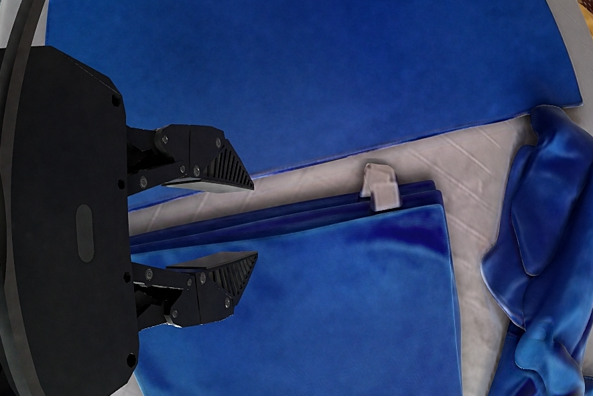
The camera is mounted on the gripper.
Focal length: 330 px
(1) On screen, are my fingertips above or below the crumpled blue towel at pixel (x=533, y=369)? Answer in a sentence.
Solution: In the picture, the fingertips are above the crumpled blue towel at pixel (x=533, y=369).
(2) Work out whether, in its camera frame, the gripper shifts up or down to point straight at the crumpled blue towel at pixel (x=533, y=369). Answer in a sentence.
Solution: To point right at the crumpled blue towel at pixel (x=533, y=369), the image-frame shift for the gripper is down.
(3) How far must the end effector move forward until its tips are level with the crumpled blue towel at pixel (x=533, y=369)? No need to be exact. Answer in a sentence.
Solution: The remaining forward travel before the fingers are even with the crumpled blue towel at pixel (x=533, y=369) is 14 cm.
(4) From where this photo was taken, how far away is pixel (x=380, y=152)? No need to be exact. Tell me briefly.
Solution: The distance from the camera to pixel (x=380, y=152) is 32 cm.
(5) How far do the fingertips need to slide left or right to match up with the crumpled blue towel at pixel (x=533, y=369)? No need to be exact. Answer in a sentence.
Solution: To be in line with the crumpled blue towel at pixel (x=533, y=369), the fingertips should slide 29 cm to the right.
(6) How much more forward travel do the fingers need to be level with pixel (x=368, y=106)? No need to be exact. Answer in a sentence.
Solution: The along-axis distance from the fingertips to pixel (x=368, y=106) works out to 11 cm.
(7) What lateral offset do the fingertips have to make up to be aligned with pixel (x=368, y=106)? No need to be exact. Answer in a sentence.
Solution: The left-right offset of pixel (x=368, y=106) with respect to the end effector is 8 cm to the right.
